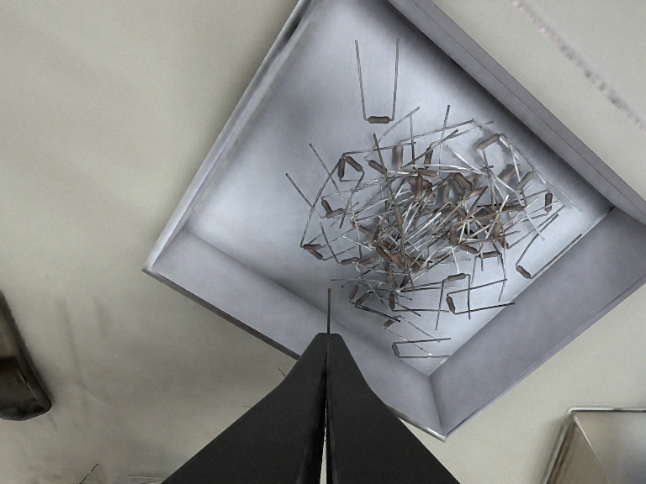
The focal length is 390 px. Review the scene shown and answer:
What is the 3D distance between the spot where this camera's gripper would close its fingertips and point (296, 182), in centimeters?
6.1

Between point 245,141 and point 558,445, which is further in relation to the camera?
point 558,445

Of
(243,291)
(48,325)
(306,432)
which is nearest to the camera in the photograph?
(306,432)

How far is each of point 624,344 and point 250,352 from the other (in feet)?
0.541

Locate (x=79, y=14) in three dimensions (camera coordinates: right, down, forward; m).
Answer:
(-0.077, -0.072, 0.125)

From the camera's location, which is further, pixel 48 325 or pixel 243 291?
pixel 48 325

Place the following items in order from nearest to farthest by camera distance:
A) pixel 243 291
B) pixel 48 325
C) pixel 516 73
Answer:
pixel 516 73, pixel 243 291, pixel 48 325

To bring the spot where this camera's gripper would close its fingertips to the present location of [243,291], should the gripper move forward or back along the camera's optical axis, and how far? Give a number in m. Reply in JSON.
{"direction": "forward", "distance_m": 0.033}

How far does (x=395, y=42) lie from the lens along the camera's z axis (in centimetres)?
12.1

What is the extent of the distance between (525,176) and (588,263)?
3.9cm

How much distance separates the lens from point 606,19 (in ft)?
0.387

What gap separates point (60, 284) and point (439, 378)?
172 mm

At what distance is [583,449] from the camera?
179mm

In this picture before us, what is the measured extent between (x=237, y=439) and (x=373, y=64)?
11.1cm

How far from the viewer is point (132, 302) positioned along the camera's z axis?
6.90 inches

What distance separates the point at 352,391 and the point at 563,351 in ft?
0.471

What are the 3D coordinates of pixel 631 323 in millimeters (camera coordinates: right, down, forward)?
(129, 34, 165)

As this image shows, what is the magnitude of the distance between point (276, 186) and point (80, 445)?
0.198m

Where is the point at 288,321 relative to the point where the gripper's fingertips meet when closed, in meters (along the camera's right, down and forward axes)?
(-0.014, -0.001, 0.036)

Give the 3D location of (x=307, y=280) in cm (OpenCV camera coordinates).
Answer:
(-0.6, 1.6, 16.1)

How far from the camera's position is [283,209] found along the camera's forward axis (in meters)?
0.148

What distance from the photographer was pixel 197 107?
136 millimetres

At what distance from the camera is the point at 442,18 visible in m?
0.091

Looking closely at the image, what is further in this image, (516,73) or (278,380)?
(278,380)

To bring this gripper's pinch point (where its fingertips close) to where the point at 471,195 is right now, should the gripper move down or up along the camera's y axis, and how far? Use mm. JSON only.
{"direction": "up", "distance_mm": 47}

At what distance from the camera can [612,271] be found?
0.417ft

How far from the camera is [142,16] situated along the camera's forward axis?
12.5cm
